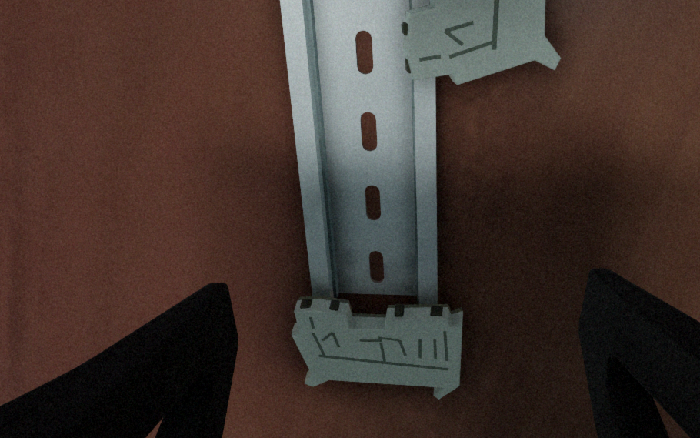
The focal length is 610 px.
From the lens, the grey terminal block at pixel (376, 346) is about 17 centimetres away.
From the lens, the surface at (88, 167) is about 18 centimetres away.
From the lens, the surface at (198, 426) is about 9 centimetres away.
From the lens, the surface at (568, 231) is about 16 centimetres away.
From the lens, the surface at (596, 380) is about 9 centimetres away.
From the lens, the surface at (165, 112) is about 16 centimetres away.
